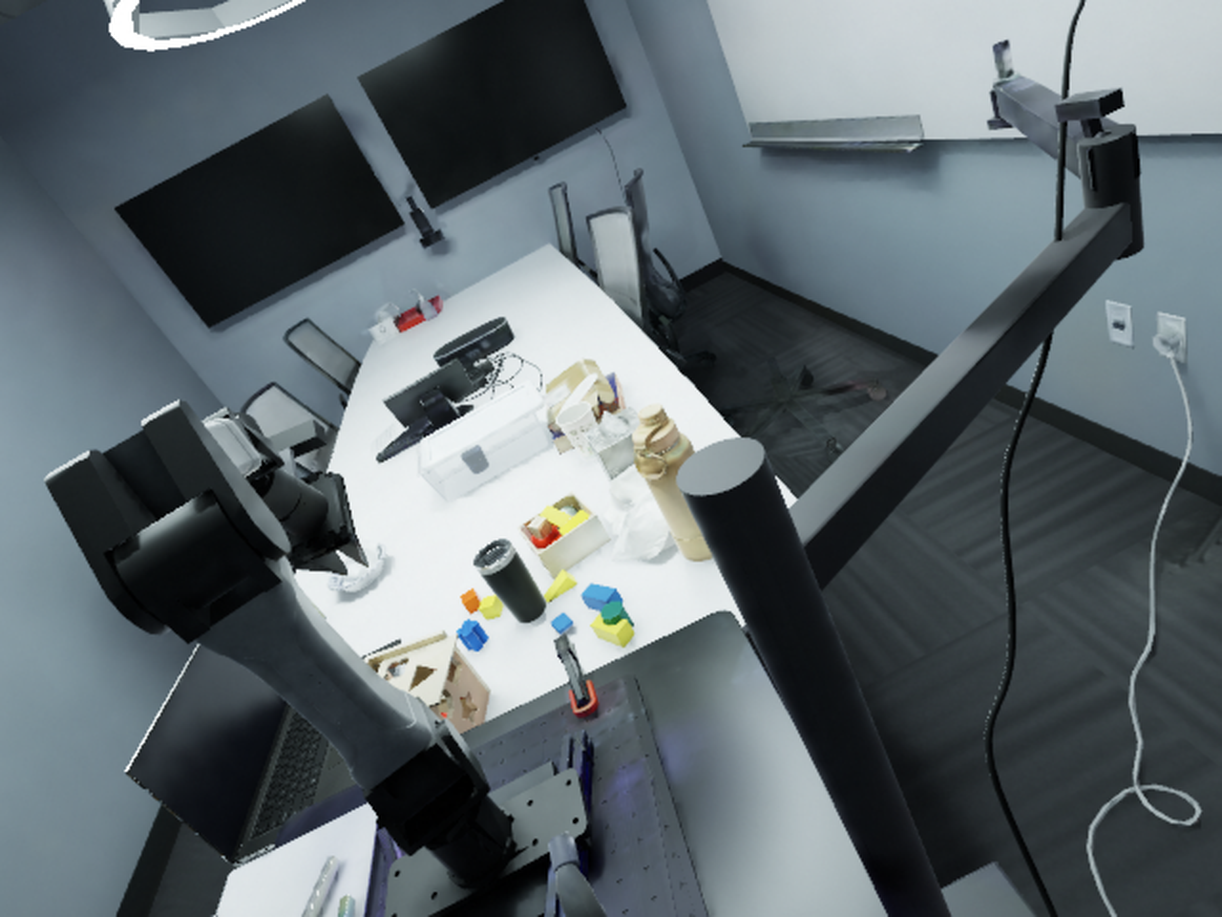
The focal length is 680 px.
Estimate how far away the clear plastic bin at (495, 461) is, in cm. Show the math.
Physical size ~ 31.7 cm
Edges: (422, 477), (547, 441)
Size in pixels = sqrt((547 - 422)**2 + (477 - 441)**2) = 130 px
Depth = focal length * physical size / size in pixels = 680 * 31.7 / 130 = 165.8 cm
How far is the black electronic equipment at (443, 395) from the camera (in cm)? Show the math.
Physical size ~ 25.8 cm
Edges: (399, 421), (471, 380)
Size in pixels = sqrt((471 - 399)**2 + (421 - 380)**2) = 83 px
Depth = focal length * physical size / size in pixels = 680 * 25.8 / 83 = 211.4 cm
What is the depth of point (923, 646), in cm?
160.7
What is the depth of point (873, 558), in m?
1.897
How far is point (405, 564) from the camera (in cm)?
154.1
